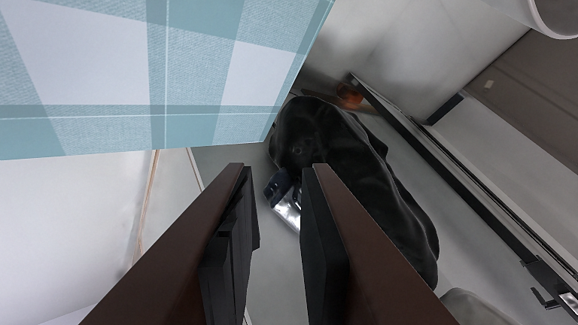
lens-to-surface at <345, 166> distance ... 16 inches
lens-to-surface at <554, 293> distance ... 23 inches
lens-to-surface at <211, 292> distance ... 1 inch
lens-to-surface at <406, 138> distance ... 33 inches
